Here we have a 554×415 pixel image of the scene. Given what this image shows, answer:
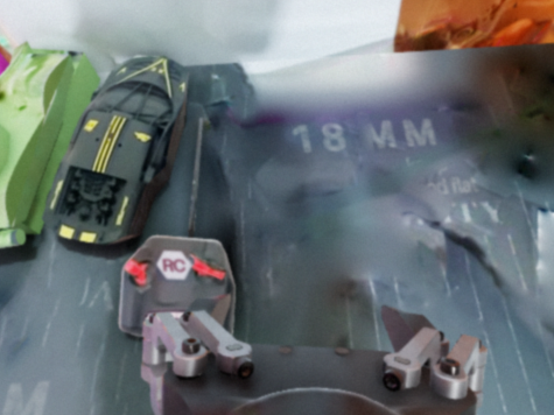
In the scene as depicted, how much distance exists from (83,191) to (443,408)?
285 millimetres

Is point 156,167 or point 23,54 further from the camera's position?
point 23,54

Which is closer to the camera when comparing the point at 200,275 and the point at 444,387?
the point at 444,387

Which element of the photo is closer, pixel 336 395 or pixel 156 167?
pixel 336 395

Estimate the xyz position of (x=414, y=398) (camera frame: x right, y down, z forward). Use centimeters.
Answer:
(3.9, 5.4, 10.7)

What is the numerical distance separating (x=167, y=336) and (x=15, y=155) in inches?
10.21

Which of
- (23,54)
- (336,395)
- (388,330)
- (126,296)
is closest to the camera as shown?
(336,395)

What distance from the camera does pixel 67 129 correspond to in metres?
0.362

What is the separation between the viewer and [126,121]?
31.2 centimetres

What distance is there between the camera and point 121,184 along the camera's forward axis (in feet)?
0.979

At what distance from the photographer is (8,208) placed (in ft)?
0.956

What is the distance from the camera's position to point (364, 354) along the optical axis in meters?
0.133

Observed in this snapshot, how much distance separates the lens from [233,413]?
0.096 m

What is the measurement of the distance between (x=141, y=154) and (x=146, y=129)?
0.84 inches

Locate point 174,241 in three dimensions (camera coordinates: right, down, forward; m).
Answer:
(-0.079, 0.026, 0.293)

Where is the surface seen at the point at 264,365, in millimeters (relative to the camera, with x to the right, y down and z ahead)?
(-4, 51, 123)

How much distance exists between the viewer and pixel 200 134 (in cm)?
36.2

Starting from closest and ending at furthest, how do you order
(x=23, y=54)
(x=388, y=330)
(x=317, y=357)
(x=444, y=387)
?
(x=444, y=387) < (x=317, y=357) < (x=388, y=330) < (x=23, y=54)

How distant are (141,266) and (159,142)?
0.103 metres

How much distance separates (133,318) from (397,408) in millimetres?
216

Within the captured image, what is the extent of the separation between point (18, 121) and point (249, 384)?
0.316 meters

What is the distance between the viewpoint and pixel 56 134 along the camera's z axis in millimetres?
346

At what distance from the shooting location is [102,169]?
0.980ft
